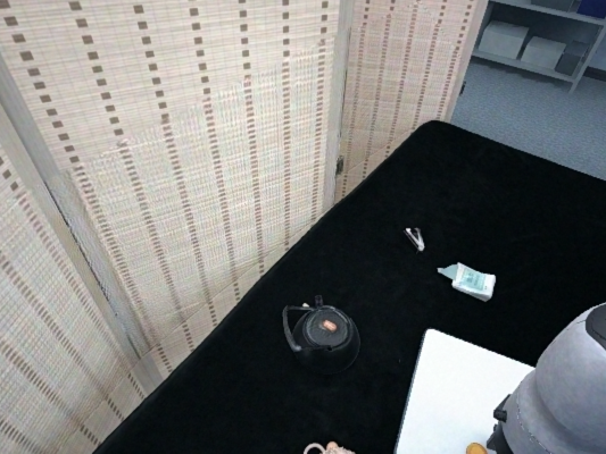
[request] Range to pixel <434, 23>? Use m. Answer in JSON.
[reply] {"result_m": 1.025}
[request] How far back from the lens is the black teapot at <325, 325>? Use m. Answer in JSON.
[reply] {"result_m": 0.606}
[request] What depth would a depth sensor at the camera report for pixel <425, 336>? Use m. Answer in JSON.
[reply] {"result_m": 0.662}
